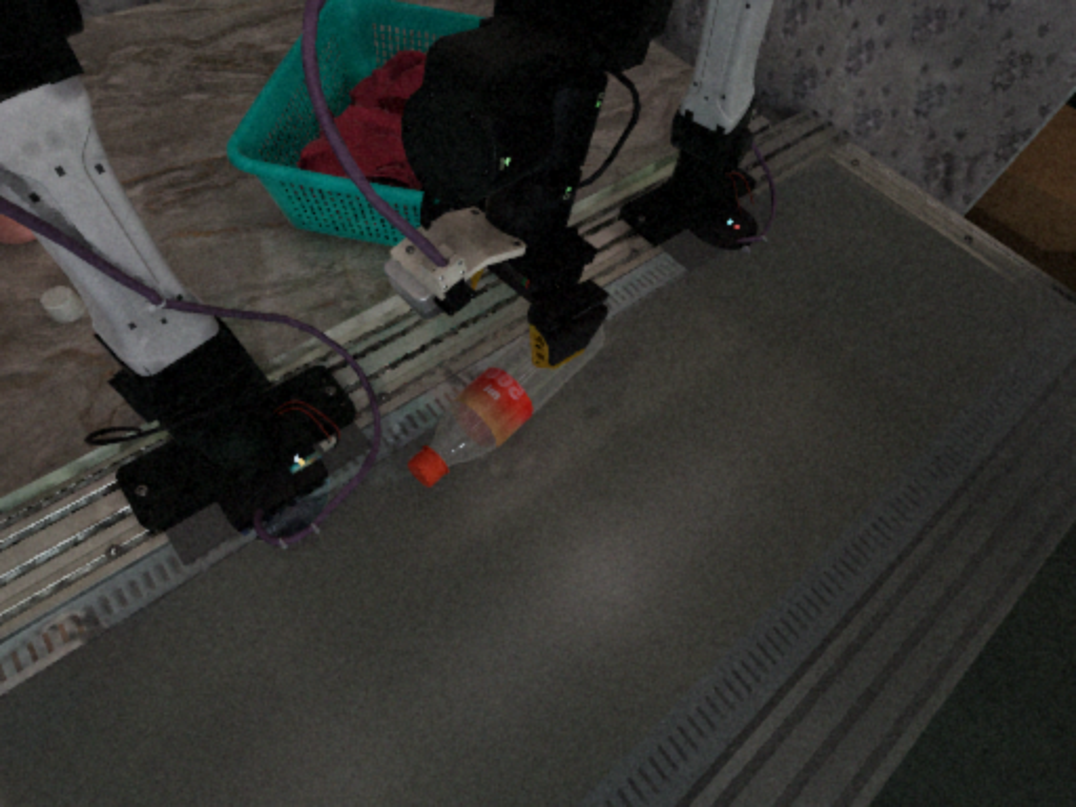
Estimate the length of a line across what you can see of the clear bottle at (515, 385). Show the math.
Real size ≈ 6.0 cm
Opposite edges: (493, 362), (537, 408)
Size in pixels = √((537 − 493)² + (408 − 362)²) = 64 px
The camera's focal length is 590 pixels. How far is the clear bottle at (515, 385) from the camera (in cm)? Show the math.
Depth = focal length × real size / size in pixels = 590 × 6.0 / 64 = 55.3 cm
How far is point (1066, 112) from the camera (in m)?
1.01
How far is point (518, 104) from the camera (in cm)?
29.1
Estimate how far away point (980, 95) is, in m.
0.75
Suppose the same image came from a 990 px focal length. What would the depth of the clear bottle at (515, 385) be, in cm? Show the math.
Depth = focal length × real size / size in pixels = 990 × 6.0 / 64 = 92.8 cm
